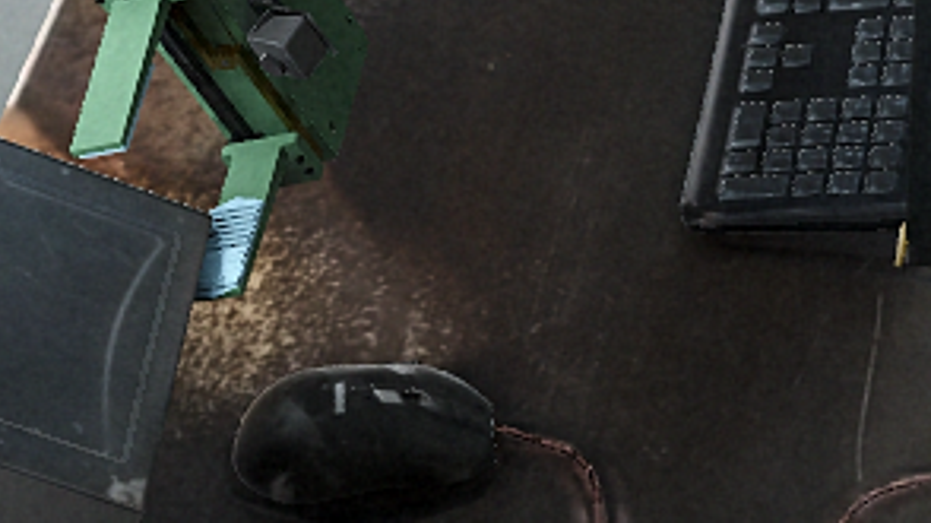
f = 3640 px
Is the black mouse @ [403, 432] small enough across to fit a 0.03m opening? True or false?
Answer:
false
Before I go further, how long is the black mouse @ [403, 432] (metres)?
Answer:
around 0.12m
